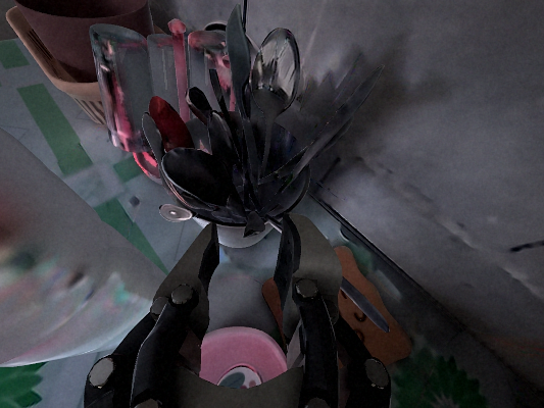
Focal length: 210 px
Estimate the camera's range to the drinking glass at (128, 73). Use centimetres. 21.5
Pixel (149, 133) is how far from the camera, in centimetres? 11.5
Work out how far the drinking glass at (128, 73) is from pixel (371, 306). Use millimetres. 311
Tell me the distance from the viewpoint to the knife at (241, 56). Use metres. 0.083
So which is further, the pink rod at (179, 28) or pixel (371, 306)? pink rod at (179, 28)
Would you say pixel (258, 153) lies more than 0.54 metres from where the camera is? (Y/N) N.
